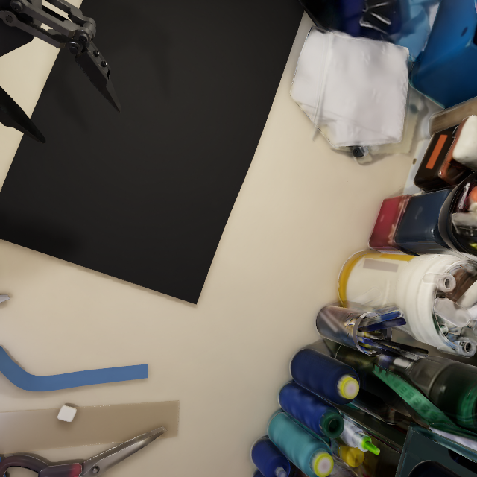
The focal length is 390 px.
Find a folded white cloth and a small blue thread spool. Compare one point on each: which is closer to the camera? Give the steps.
Folded white cloth: pixel (338, 89), depth ≈ 59.1 cm
Small blue thread spool: pixel (274, 460), depth ≈ 50.2 cm
Comparison: 50.2 < 59.1
Closer: small blue thread spool
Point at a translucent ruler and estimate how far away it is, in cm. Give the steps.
Pixel: (116, 417)
Opposite edges: (88, 406), (91, 445)
Size in the image = √((91 - 88)² + (445 - 406)²) = 39 px
Real size ≈ 4.7 cm
Depth = focal length · real size / size in the image = 390 · 4.7 / 39 = 47.0 cm
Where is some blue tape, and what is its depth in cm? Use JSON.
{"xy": [35, 383], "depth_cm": 46.1}
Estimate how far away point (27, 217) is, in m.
0.47
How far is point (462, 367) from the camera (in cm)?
42.8
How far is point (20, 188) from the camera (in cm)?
46.8
